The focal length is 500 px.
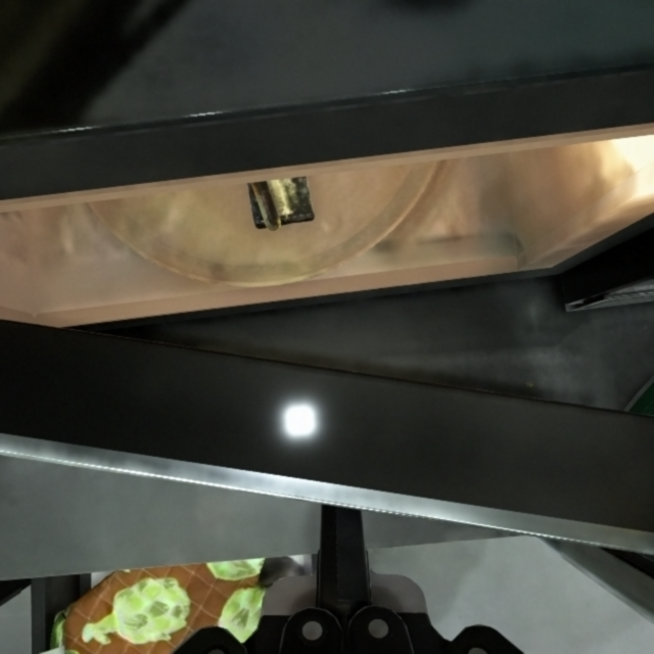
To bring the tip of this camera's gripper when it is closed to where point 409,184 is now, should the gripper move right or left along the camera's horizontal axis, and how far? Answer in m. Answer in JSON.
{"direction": "right", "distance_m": 0.057}

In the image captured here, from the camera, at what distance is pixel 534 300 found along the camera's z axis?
43.2 centimetres

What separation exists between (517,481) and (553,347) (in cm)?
35.0

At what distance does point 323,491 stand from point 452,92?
10.3cm

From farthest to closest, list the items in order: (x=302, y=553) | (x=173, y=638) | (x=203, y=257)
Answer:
1. (x=173, y=638)
2. (x=302, y=553)
3. (x=203, y=257)

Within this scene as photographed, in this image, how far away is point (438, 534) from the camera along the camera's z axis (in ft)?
1.34

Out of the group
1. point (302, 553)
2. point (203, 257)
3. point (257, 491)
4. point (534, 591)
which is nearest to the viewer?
point (257, 491)

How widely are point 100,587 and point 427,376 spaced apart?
370mm

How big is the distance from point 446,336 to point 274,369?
0.33m

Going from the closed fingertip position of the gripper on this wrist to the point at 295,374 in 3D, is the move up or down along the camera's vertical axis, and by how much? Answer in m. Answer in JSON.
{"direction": "up", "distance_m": 0.043}

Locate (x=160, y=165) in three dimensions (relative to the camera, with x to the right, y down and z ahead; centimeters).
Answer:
(-4.8, -4.6, 14.2)

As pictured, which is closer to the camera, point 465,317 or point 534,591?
point 465,317

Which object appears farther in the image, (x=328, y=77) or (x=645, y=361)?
(x=645, y=361)

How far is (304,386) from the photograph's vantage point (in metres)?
0.12

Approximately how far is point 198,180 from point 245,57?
46 millimetres

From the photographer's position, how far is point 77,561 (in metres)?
0.41

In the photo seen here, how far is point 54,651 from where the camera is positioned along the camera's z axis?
17.59 inches

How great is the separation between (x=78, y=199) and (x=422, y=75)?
0.362ft

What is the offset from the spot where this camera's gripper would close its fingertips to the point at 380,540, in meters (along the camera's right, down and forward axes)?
(0.041, 0.122, 0.265)

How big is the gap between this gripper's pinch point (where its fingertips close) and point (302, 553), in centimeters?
29.6

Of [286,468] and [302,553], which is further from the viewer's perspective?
[302,553]

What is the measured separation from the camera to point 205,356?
0.380ft

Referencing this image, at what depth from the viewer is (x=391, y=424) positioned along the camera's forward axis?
0.11 meters

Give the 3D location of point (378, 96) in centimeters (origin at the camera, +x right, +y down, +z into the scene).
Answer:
(1.3, -5.7, 12.3)

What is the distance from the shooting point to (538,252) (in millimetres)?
331

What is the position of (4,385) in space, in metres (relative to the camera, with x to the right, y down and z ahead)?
(-0.075, 0.014, 0.115)

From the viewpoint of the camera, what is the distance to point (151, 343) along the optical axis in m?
0.12
